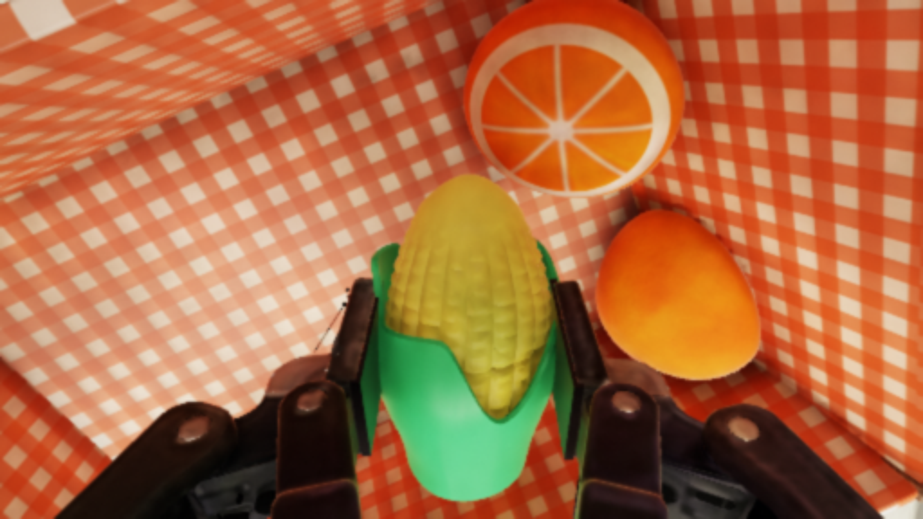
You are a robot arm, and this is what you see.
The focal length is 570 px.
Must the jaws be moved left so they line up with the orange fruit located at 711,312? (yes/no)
no

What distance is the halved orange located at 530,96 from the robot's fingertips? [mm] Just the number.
55

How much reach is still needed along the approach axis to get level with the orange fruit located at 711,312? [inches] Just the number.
0.4

